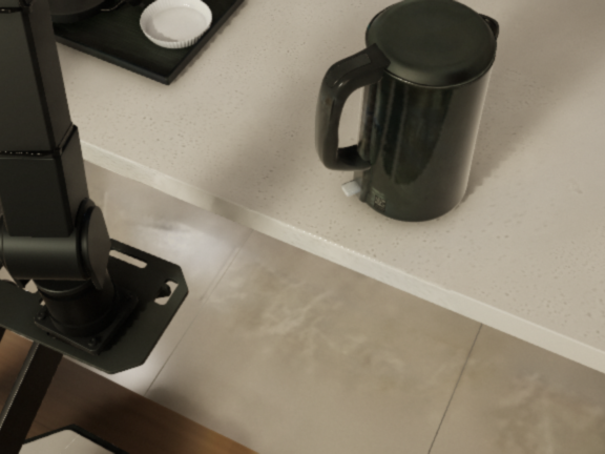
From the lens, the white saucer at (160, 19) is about 45 in away.
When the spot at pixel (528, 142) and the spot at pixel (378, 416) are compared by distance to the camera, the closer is the spot at pixel (528, 142).
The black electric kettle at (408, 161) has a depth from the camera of 33 in.
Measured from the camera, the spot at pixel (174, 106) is 41 in away.
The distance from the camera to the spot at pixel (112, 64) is 43 in.
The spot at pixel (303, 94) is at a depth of 42 in.
